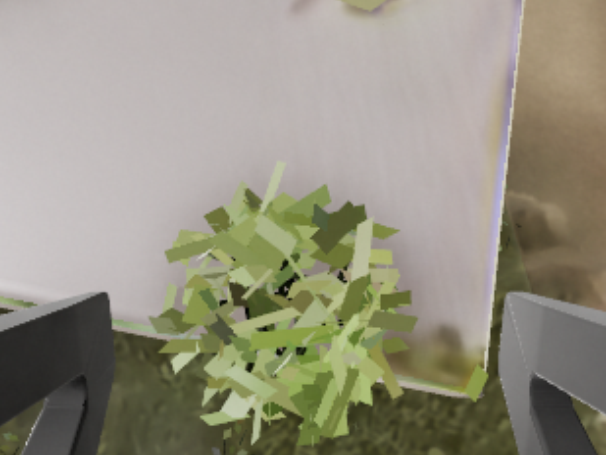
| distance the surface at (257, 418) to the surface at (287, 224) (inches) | 1.5 |
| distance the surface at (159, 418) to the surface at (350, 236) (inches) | 30.8 |
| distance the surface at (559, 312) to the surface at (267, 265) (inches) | 2.6 |
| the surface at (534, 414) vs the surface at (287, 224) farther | surface at (287, 224) |
